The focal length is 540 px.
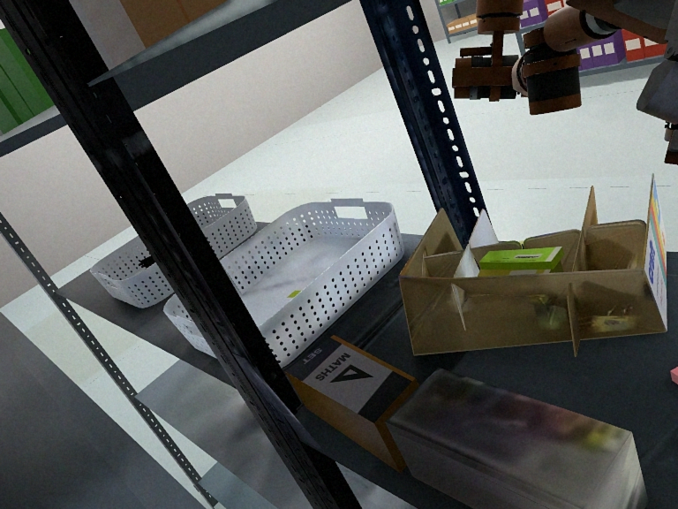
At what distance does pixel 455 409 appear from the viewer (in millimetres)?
417

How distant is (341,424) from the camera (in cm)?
52.9

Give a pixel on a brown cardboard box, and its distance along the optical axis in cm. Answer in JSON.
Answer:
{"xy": [448, 315], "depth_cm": 56.9}

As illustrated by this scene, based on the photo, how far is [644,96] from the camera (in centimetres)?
37.9

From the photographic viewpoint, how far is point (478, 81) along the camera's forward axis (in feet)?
3.185

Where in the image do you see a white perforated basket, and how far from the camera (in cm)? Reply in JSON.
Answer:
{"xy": [311, 286], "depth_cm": 69.4}

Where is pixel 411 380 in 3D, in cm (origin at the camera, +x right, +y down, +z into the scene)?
(6.3, 11.0, 47.4)

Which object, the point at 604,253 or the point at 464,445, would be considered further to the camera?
the point at 604,253

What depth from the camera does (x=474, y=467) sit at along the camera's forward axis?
0.375m

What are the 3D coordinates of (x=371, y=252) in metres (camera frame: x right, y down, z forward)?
(0.045, -0.003, 0.760)

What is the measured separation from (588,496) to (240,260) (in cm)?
69.8

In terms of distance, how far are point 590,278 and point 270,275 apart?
1.917 ft

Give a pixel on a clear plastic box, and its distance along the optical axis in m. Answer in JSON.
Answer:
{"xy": [568, 463], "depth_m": 0.338}

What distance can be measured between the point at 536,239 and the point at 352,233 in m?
0.404

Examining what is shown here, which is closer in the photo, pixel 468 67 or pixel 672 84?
pixel 672 84

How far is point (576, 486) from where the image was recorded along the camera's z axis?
32.4 cm

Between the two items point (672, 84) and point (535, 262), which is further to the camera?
point (535, 262)

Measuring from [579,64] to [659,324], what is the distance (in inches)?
14.96

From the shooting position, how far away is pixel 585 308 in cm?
49.9

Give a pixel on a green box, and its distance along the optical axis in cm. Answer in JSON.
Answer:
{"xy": [523, 255], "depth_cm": 55.6}

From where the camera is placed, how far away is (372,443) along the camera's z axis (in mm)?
483
